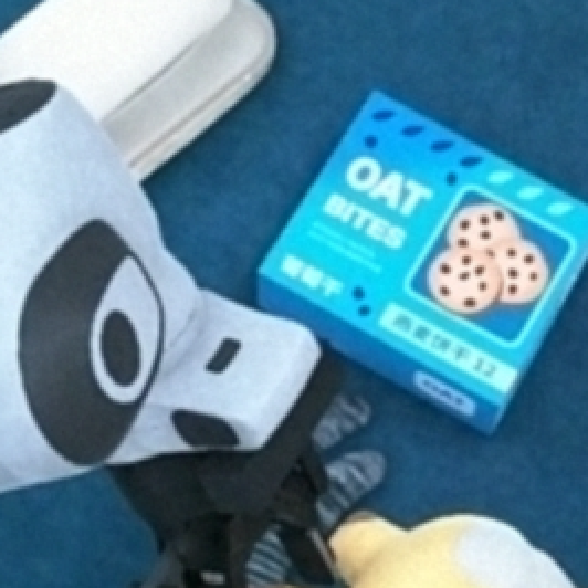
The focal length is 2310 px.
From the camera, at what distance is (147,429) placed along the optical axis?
1.046m

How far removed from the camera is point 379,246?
4.492 ft

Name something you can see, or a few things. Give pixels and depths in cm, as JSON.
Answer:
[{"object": "blue cookie box", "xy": [471, 279], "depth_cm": 136.2}]

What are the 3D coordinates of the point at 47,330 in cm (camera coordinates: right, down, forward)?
(-9.9, 1.5, 92.9)

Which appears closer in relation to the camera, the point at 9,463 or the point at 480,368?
the point at 9,463

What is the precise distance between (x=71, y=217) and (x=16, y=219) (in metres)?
0.029

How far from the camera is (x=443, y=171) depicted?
4.554 feet

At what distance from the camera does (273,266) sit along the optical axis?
136.3 cm

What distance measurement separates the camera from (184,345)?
104.6 centimetres

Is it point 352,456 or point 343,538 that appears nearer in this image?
point 343,538

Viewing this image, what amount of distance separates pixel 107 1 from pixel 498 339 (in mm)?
316

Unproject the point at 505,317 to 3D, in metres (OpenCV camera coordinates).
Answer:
(0.123, 0.014, 1.354)

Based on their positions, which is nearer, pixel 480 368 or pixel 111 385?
pixel 111 385

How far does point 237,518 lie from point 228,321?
112 millimetres

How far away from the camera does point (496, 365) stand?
1343mm

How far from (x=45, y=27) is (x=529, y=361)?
0.355 metres

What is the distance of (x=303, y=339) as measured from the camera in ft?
3.445

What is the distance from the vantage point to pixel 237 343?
1.048 metres
